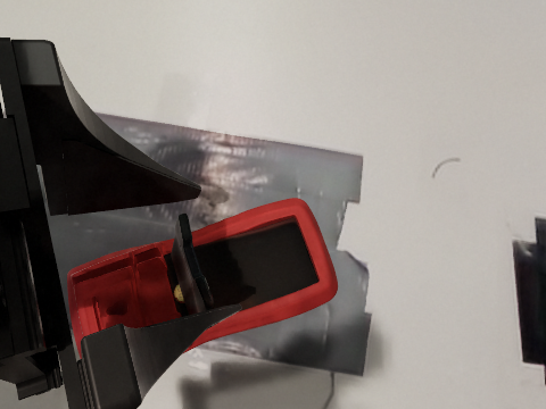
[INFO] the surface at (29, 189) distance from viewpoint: 0.11 metres
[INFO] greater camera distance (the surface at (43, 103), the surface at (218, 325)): the surface at (218, 325)
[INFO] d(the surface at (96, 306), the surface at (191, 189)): 0.10 metres
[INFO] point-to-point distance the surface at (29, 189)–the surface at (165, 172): 0.09 metres
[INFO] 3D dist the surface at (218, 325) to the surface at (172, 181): 0.11 metres
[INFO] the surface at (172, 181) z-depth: 0.21 metres
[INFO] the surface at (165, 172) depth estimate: 0.20 metres
